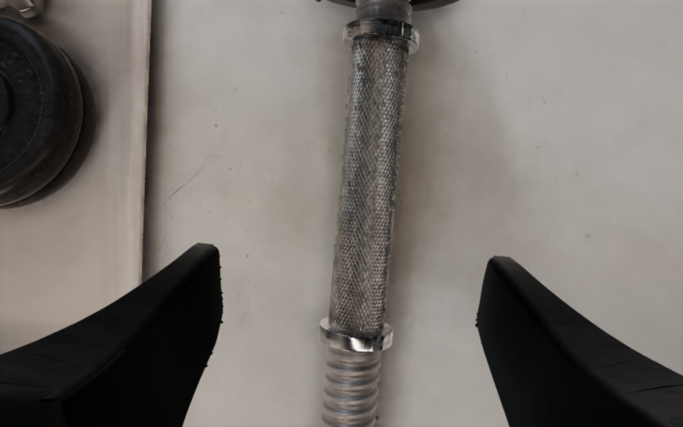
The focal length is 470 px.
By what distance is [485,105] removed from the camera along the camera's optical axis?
0.794 ft

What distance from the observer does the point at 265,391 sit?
23.7 centimetres

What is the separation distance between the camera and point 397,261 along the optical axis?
0.24 m

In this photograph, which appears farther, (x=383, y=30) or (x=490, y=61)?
(x=490, y=61)

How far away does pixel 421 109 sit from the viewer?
24.4 centimetres

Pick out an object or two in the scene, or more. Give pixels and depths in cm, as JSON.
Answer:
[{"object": "silver dumbbell bar", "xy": [381, 44], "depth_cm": 19.2}]

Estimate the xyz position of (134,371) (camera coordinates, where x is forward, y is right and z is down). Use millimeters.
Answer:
(80, -35, 27)

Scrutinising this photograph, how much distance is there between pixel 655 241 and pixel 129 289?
260mm

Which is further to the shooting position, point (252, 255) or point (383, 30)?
point (252, 255)

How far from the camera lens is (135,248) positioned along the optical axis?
23.1 centimetres

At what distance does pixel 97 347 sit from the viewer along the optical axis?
7.7 centimetres

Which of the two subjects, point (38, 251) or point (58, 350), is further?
point (38, 251)

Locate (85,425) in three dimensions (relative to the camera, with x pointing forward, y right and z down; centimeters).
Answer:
(6.5, -3.5, 2.9)

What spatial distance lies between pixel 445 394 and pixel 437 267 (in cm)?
6.2

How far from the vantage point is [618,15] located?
0.794 feet

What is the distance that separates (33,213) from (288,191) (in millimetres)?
134

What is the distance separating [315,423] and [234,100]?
0.17m

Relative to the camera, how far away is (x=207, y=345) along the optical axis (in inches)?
4.68
